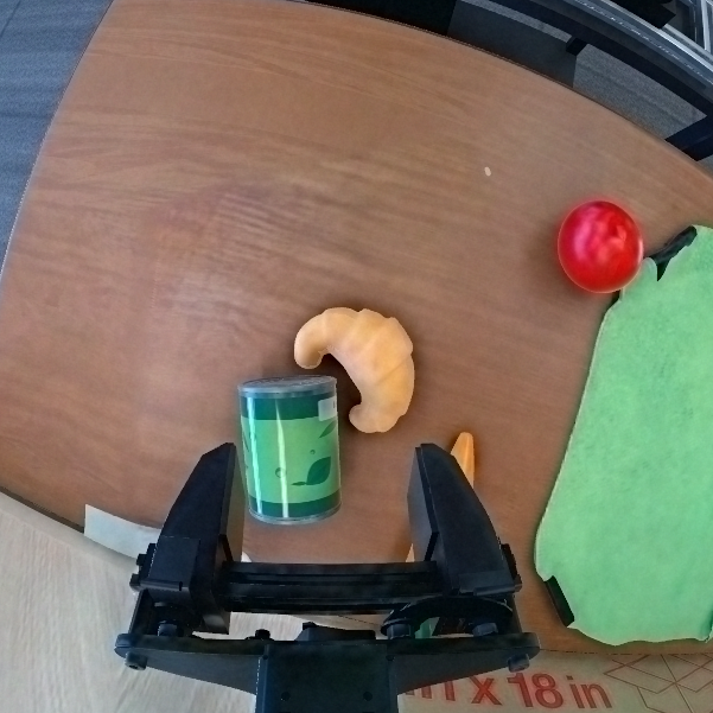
### I'd like the distance from the camera to the green can at (x=301, y=419). In metres, please. Just the number.
0.185

### I'd like the distance from the camera to the curved toy food at (x=383, y=373). In metres, please. Just the number.
0.203

### I'd like the distance from the camera to the red round toy fruit at (x=589, y=246). In metres, please. Just the number.
0.190

